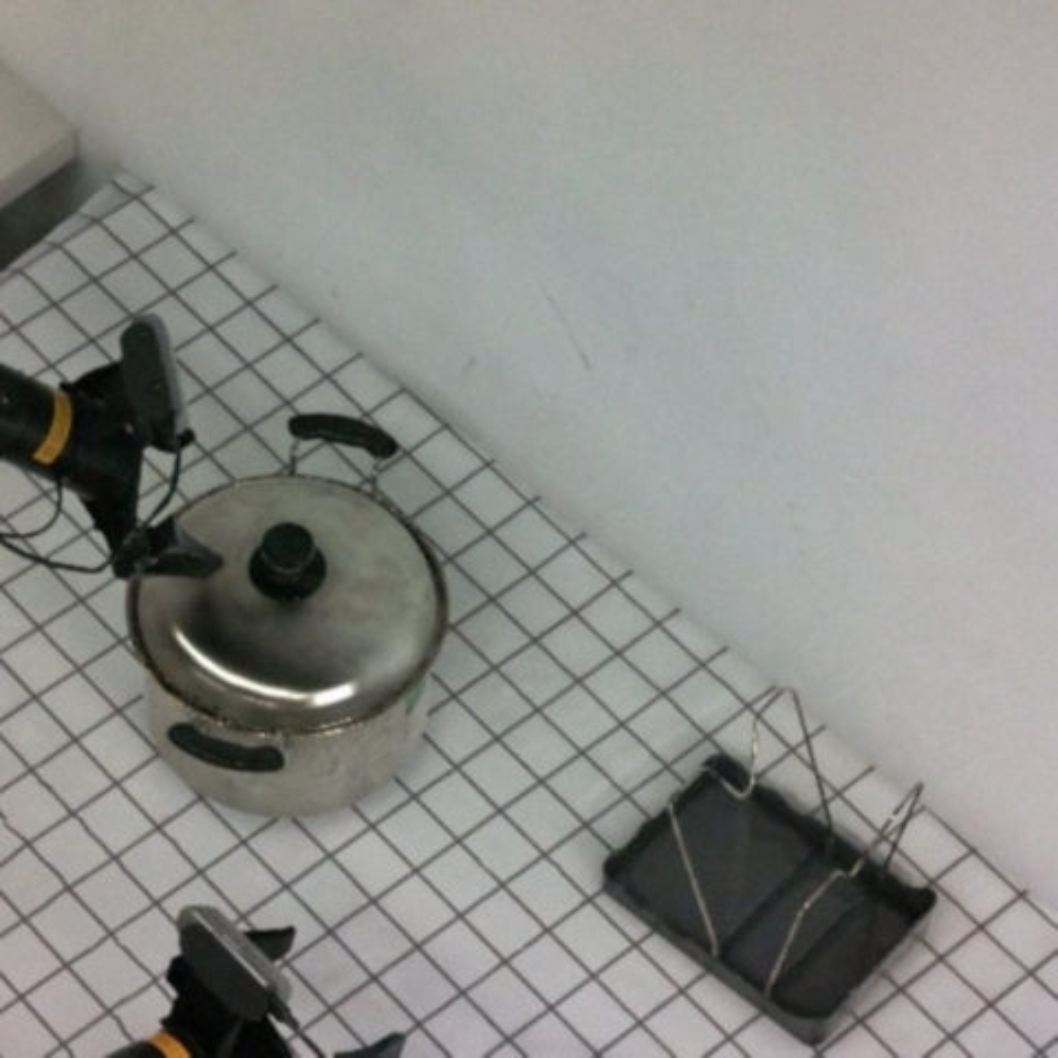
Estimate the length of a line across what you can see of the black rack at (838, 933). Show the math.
Real span ≈ 20.8 cm
Opposite edges: (687, 779), (910, 950)
Span in pixels = √((910 − 687)² + (950 − 779)²) = 281 px
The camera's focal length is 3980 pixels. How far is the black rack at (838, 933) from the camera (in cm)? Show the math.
Depth = focal length × real span / span in pixels = 3980 × 20.8 / 281 = 294.6 cm
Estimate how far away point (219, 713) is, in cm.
270.8
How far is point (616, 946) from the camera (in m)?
2.752
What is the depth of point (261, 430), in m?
3.017
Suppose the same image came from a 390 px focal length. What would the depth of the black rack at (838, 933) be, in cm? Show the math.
Depth = focal length × real span / span in pixels = 390 × 20.8 / 281 = 28.9 cm
